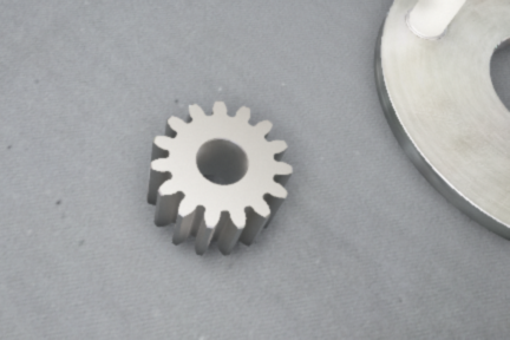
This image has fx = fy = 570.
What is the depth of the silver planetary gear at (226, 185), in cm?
16.7
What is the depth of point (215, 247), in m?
0.183
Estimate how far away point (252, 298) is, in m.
0.177
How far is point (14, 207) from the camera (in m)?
0.180
